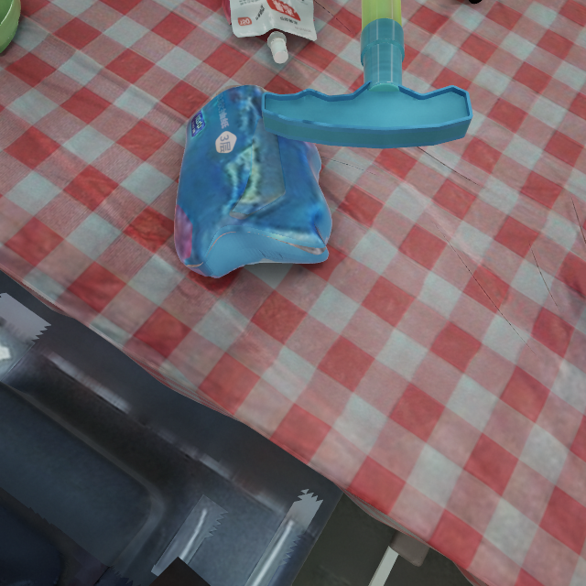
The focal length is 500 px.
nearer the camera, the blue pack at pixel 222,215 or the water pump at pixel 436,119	The water pump
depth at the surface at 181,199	0.380 meters
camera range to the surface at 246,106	0.386 meters
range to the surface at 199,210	0.366 meters
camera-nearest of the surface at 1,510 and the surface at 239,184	The surface at 239,184
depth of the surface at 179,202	0.381 meters
